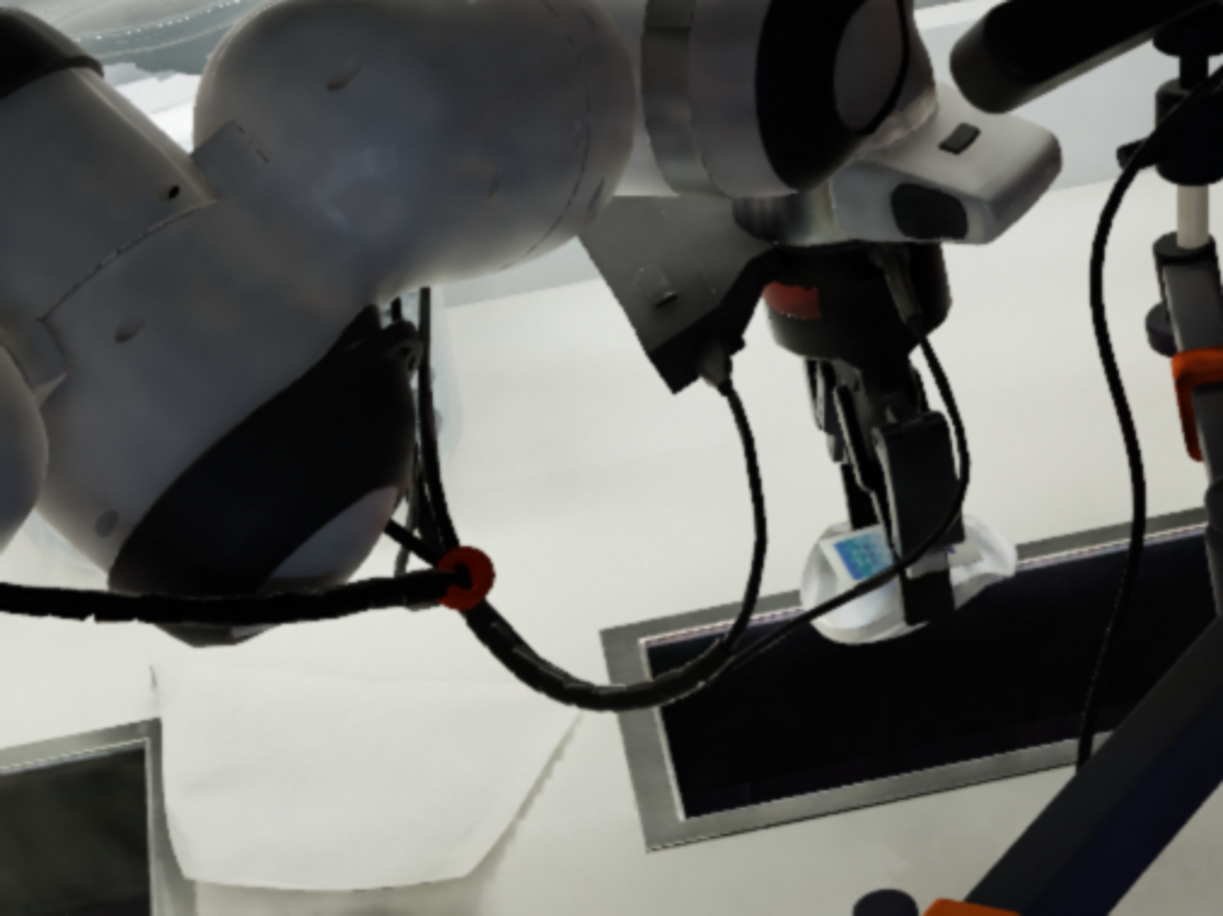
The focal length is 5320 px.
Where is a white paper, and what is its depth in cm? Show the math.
Position in the image: (240, 822)
Endpoints: (162, 771), (526, 794)
Apparent span = √((526 - 162)² + (794 - 771)²) = 365 px
Actual span ≈ 15.4 cm
Depth = focal length · actual span / apparent span = 5320 · 15.4 / 365 = 224.5 cm
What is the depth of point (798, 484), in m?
2.39
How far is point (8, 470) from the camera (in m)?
1.56
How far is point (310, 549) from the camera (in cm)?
161.5
